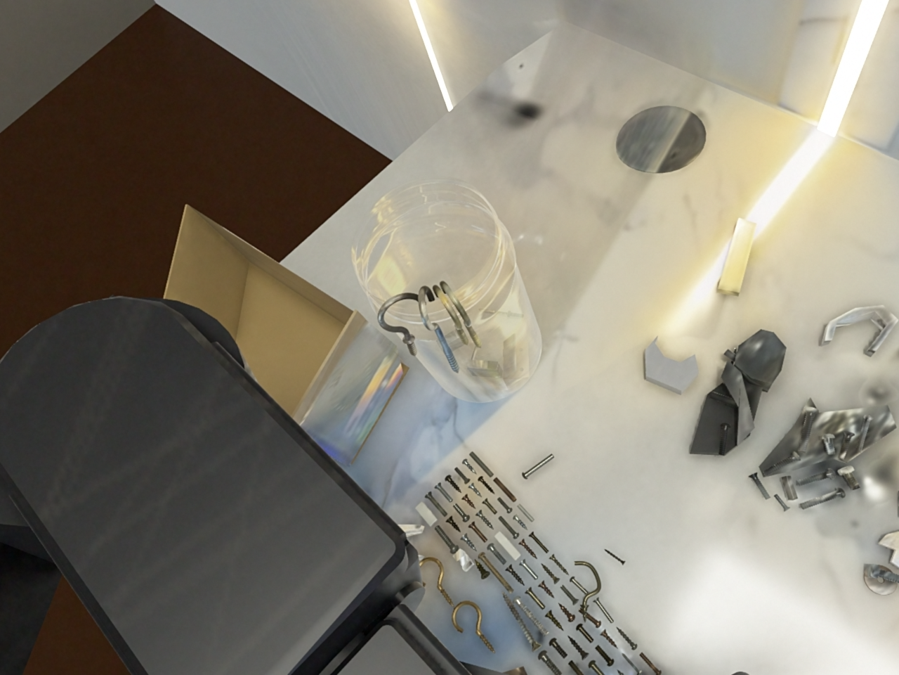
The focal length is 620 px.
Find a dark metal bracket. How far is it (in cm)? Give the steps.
Pixel: (728, 404)
Edges: (714, 454), (765, 330)
Size in the image = √((765 − 714)² + (454 − 330)²) = 134 px
Actual size ≈ 11.2 cm
Depth = focal length × actual size ÷ size in the image = 620 × 11.2 ÷ 134 = 51.8 cm
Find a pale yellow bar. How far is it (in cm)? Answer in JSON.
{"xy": [743, 238], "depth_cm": 56.7}
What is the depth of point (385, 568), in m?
0.194
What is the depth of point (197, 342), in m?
0.235
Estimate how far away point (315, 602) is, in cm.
18.7
